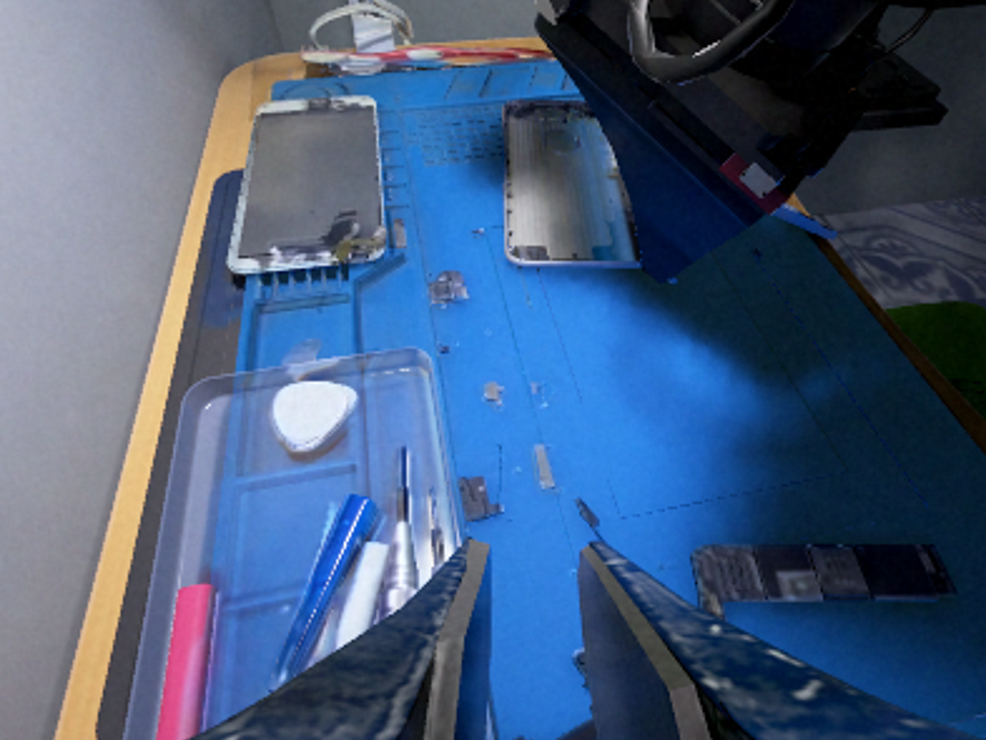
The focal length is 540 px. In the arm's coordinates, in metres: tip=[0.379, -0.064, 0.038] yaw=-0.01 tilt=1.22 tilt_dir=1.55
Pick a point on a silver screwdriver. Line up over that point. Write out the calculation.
Silver screwdriver: pixel (395, 578)
Going straight down, the gripper lands at: (513, 630)
Error right in the picture ~ -0.037 m
Error up in the picture ~ 0.011 m
Picture right, in the arm's axes = (cos(yaw), sin(yaw)) = (cos(-0.01), sin(-0.01)) = (1.000, -0.010)
Picture up, in the arm's axes = (-sin(yaw), cos(yaw)) = (0.010, 1.000)
Move = error right * picture right + error up * picture up = -0.037 * (1.000, -0.010) + 0.011 * (0.010, 1.000) = (-0.037, 0.011) m
Target = tip + move = (0.379, -0.064) + (-0.037, 0.011) = (0.342, -0.053) m
Length of the move = sqrt((-0.037)**2 + 0.011**2) = 0.039 m
Lined up to begin with (within 0.02 m)? 0.039 >= 0.02, so no
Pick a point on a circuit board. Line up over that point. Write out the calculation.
Circuit board: pixel (716, 578)
Going straight down, the gripper lands at: (513, 630)
Error right in the picture ~ 0.071 m
Error up in the picture ~ 0.016 m
Picture right, in the arm's axes = (cos(yaw), sin(yaw)) = (cos(-0.01), sin(-0.01)) = (1.000, -0.010)
Picture up, in the arm's axes = (-sin(yaw), cos(yaw)) = (0.010, 1.000)
Move = error right * picture right + error up * picture up = 0.071 * (1.000, -0.010) + 0.016 * (0.010, 1.000) = (0.071, 0.015) m
Target = tip + move = (0.379, -0.064) + (0.071, 0.015) = (0.450, -0.049) m
Length of the move = sqrt(0.071**2 + 0.015**2) = 0.073 m
Lined up to begin with (within 0.02 m)? 0.073 >= 0.02, so no
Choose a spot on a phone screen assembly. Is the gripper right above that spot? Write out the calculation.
Phone screen assembly: pixel (332, 164)
Going straight down, the gripper lands at: (513, 630)
Error right in the picture ~ -0.100 m
Error up in the picture ~ 0.232 m
Picture right, in the arm's axes = (cos(yaw), sin(yaw)) = (cos(-0.01), sin(-0.01)) = (1.000, -0.010)
Picture up, in the arm's axes = (-sin(yaw), cos(yaw)) = (0.010, 1.000)
Move = error right * picture right + error up * picture up = -0.100 * (1.000, -0.010) + 0.232 * (0.010, 1.000) = (-0.098, 0.233) m
Target = tip + move = (0.379, -0.064) + (-0.098, 0.233) = (0.281, 0.169) m
Length of the move = sqrt((-0.098)**2 + 0.233**2) = 0.253 m
Lined up (within 0.02 m)? 0.253 >= 0.02, so no
